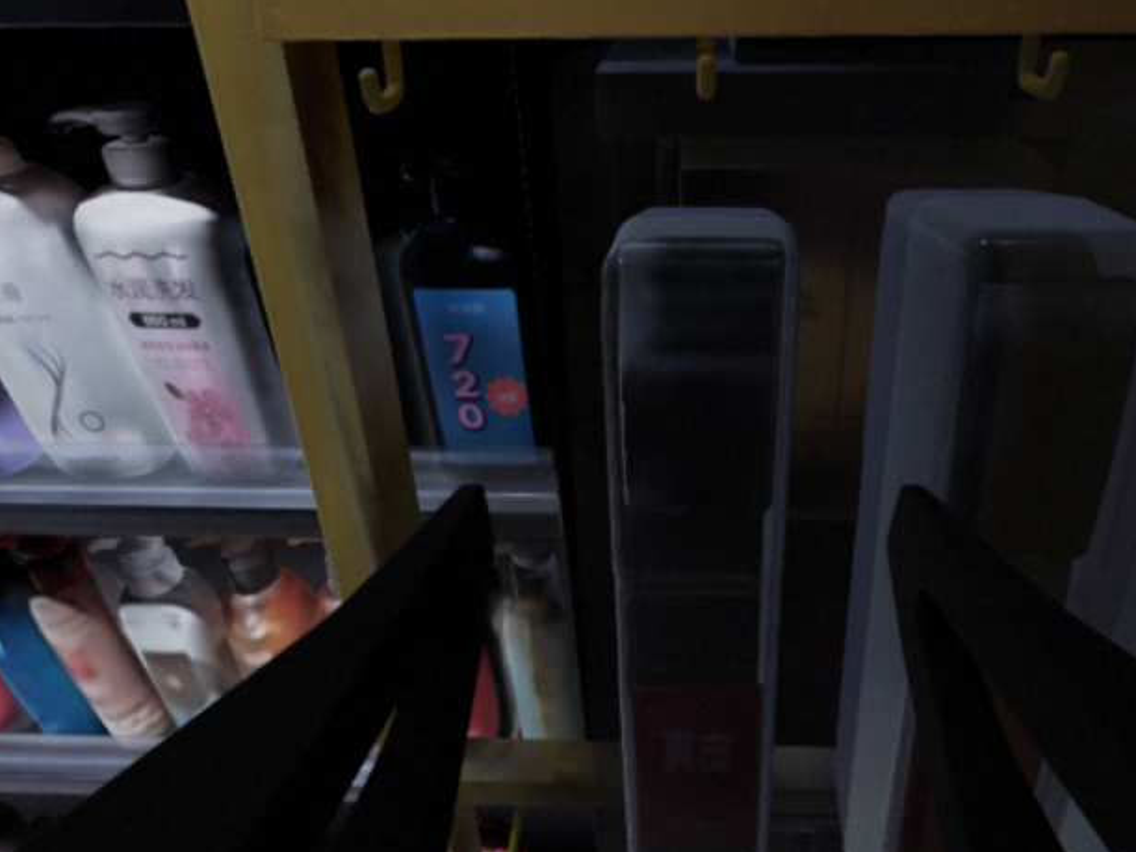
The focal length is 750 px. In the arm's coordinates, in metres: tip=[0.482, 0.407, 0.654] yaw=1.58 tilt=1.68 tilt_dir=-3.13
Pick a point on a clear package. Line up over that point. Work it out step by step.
Clear package: at (693, 773)
Spot straight below the gripper: below the picture
Error right in the picture ~ 0.003 m
Error up in the picture ~ 0.042 m
Picture right, in the arm's axes = (cos(yaw), sin(yaw)) = (cos(1.58), sin(1.58)) = (-0.009, 1.000)
Picture up, in the arm's axes = (-sin(yaw), cos(yaw)) = (-1.000, -0.009)
Move = error right * picture right + error up * picture up = 0.003 * (-0.009, 1.000) + 0.042 * (-1.000, -0.009) = (-0.042, 0.003) m
Target = tip + move = (0.482, 0.407) + (-0.042, 0.003) = (0.440, 0.410) m
Length of the move = sqrt((-0.042)**2 + 0.003**2) = 0.042 m
Lined up before the move (within 0.02 m)? 0.042 >= 0.02, so no
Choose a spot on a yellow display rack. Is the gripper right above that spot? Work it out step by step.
Yellow display rack: at (312, 268)
Spot straight below the gripper: below the picture
Error right in the picture ~ -0.111 m
Error up in the picture ~ 0.123 m
Picture right, in the arm's axes = (cos(yaw), sin(yaw)) = (cos(1.58), sin(1.58)) = (-0.009, 1.000)
Picture up, in the arm's axes = (-sin(yaw), cos(yaw)) = (-1.000, -0.009)
Move = error right * picture right + error up * picture up = -0.111 * (-0.009, 1.000) + 0.123 * (-1.000, -0.009) = (-0.122, -0.112) m
Target = tip + move = (0.482, 0.407) + (-0.122, -0.112) = (0.360, 0.295) m
Length of the move = sqrt((-0.122)**2 + (-0.112)**2) = 0.166 m
Lined up (within 0.02 m)? 0.166 >= 0.02, so no
